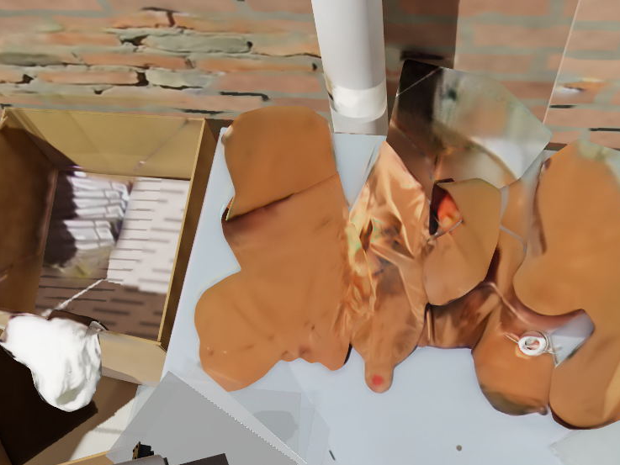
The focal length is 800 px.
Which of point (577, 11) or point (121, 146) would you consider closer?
point (577, 11)

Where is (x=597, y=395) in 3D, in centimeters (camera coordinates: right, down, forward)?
(39.5, 22.4, 112.7)

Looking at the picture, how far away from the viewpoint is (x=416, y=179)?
1269mm

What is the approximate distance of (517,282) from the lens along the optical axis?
1200 mm

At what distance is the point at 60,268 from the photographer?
5.788 ft

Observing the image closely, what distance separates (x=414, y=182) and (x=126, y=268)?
755 millimetres

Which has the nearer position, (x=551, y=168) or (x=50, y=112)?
(x=551, y=168)

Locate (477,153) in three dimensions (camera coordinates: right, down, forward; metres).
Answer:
(0.269, -0.127, 1.311)

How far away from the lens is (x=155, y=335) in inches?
66.07

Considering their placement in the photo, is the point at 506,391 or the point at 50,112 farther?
the point at 50,112

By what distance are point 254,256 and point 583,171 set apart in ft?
1.729

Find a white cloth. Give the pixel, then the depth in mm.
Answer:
[66, 388], 1403 mm

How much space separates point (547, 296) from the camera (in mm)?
1189

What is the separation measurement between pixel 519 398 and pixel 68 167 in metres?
1.198

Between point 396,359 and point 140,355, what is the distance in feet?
1.899

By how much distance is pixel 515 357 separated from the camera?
1182 millimetres

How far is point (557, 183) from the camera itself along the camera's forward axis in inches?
49.58

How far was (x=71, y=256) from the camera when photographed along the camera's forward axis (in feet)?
5.815
